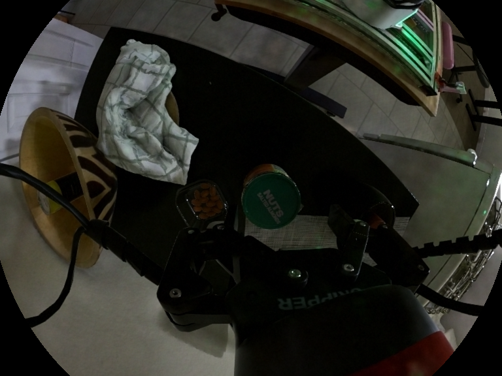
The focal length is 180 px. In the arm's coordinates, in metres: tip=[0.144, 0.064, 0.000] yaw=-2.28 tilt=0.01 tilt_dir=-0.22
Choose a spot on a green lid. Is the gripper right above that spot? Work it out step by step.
Green lid: at (265, 207)
Spot straight below the gripper: (272, 181)
Offset right in the picture ≈ -0.010 m
Offset up in the picture ≈ -0.038 m
Picture right, in the arm's axes = (cos(yaw), sin(yaw)) = (cos(-2.28), sin(-2.28)) = (-0.651, -0.759)
Picture up, in the arm's axes = (-sin(yaw), cos(yaw)) = (0.759, -0.651)
Move = offset right × picture right + offset up × picture up = -0.010 × (-0.651, -0.759) + (-0.038) × (0.759, -0.651) = (-0.022, 0.032) m
New position = tip + move = (0.144, 0.064) + (-0.022, 0.032) = (0.122, 0.096) m
Length of the move = √((-0.022)² + 0.032²) = 0.039 m
Lined up (within 0.02 m)? 0.039 ≥ 0.02, so no
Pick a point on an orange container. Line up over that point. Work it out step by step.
Orange container: at (261, 171)
Spot straight below the gripper: (272, 181)
Offset right in the picture ≈ -0.016 m
Offset up in the picture ≈ 0.010 m
Picture right, in the arm's axes = (cos(yaw), sin(yaw)) = (cos(-2.28), sin(-2.28)) = (-0.651, -0.759)
Picture up, in the arm's axes = (-sin(yaw), cos(yaw)) = (0.759, -0.651)
Move = offset right × picture right + offset up × picture up = -0.016 × (-0.651, -0.759) + 0.010 × (0.759, -0.651) = (0.018, 0.006) m
New position = tip + move = (0.144, 0.064) + (0.018, 0.006) = (0.162, 0.070) m
Length of the move = √(0.018² + 0.006²) = 0.019 m
Lined up already (within 0.02 m)? 0.019 < 0.02, so yes
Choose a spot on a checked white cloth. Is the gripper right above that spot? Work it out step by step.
Checked white cloth: at (140, 149)
Spot straight below the gripper: (272, 181)
Offset right in the picture ≈ -0.202 m
Offset up in the picture ≈ 0.049 m
Picture right, in the arm's axes = (cos(yaw), sin(yaw)) = (cos(-2.28), sin(-2.28)) = (-0.651, -0.759)
Picture up, in the arm's axes = (-sin(yaw), cos(yaw)) = (0.759, -0.651)
Move = offset right × picture right + offset up × picture up = -0.202 × (-0.651, -0.759) + 0.049 × (0.759, -0.651) = (0.169, 0.121) m
New position = tip + move = (0.144, 0.064) + (0.169, 0.121) = (0.313, 0.185) m
Length of the move = √(0.169² + 0.121²) = 0.208 m
Lined up (within 0.02 m)? 0.208 ≥ 0.02, so no
